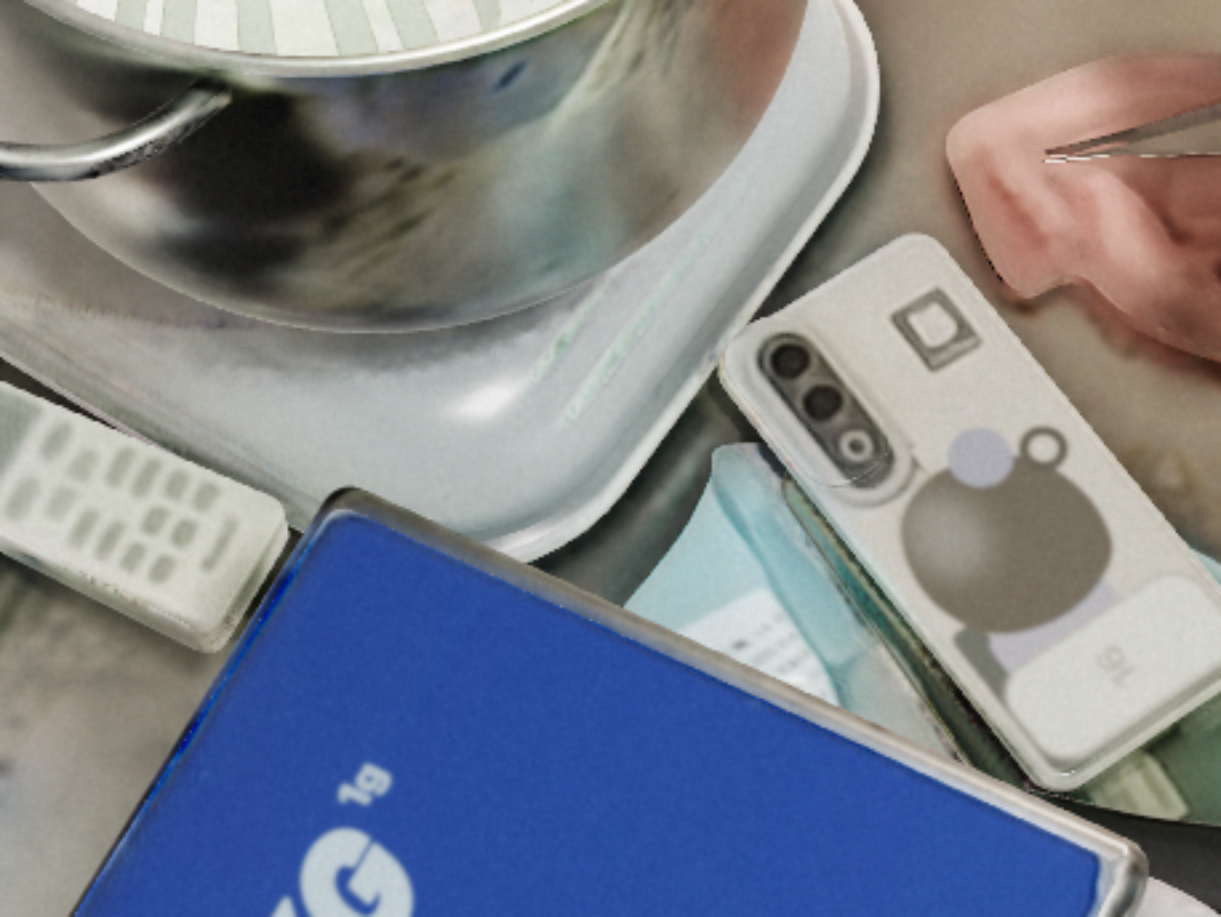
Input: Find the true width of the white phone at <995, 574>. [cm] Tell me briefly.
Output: Somewhere near 7.6 cm.
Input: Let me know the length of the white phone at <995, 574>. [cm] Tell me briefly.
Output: around 16.2 cm
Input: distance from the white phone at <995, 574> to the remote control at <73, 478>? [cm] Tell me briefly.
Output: 25.4 cm or so.
